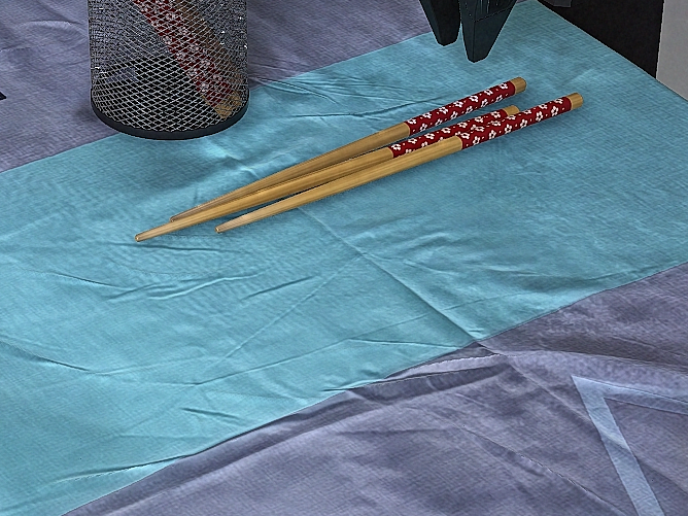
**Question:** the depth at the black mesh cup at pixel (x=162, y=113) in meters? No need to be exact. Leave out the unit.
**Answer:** 1.5

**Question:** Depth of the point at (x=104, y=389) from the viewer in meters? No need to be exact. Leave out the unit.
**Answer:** 1.3

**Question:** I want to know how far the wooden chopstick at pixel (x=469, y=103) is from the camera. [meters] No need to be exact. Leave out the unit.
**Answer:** 1.5

